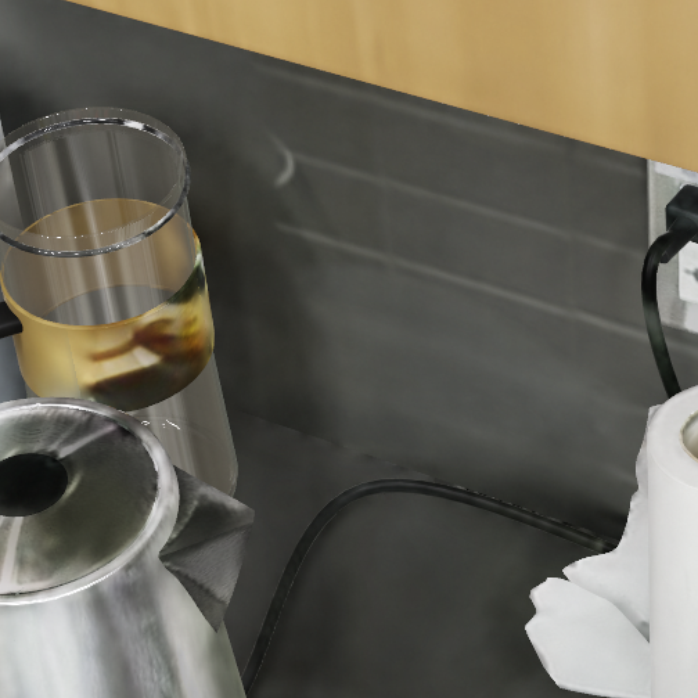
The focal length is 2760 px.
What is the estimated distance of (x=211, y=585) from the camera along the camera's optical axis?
3.636 ft

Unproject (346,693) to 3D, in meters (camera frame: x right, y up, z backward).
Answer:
(-0.001, -0.165, -1.320)

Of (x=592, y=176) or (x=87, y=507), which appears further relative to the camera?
(x=592, y=176)

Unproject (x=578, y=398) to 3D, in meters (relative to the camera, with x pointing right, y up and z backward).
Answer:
(0.110, -0.024, -1.329)

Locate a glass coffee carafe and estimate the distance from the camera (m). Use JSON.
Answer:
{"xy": [90, 177], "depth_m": 1.357}

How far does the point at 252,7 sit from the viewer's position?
2.735 ft

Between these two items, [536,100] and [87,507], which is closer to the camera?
[536,100]

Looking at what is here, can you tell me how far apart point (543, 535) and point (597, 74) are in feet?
2.08

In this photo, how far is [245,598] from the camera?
54.02 inches

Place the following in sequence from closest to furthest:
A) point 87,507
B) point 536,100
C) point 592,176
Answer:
point 536,100, point 87,507, point 592,176

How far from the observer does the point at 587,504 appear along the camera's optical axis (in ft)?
4.51

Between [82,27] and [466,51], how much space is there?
0.57 metres

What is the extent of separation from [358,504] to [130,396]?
0.15 m

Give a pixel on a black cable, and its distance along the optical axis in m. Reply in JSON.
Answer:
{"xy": [600, 546], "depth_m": 1.369}

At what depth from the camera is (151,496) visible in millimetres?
1091

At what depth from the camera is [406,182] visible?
1296 mm

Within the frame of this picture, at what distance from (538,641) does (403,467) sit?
19.3 centimetres

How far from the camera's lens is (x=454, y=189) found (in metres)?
1.28

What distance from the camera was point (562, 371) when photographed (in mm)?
1323
